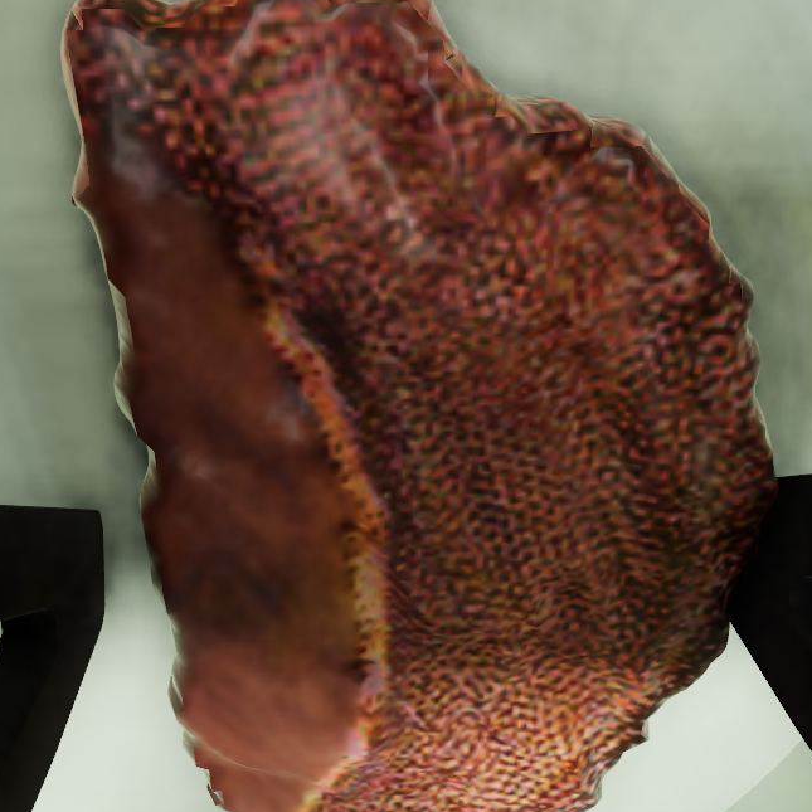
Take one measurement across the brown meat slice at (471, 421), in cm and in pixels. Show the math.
Real span ≈ 6.1 cm
Opposite edges: (142, 485), (760, 365)
Span in pixels = √((760 - 142)² + (485 - 365)²) = 630 px
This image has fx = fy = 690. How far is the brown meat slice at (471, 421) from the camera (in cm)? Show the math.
Depth = focal length × real span / span in pixels = 690 × 6.1 / 630 = 6.7 cm
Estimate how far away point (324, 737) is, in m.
0.084
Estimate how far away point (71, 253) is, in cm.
7.0
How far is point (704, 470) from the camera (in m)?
0.069
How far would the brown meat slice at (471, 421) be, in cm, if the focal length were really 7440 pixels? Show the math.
Depth = focal length × real span / span in pixels = 7440 × 6.1 / 630 = 72.0 cm
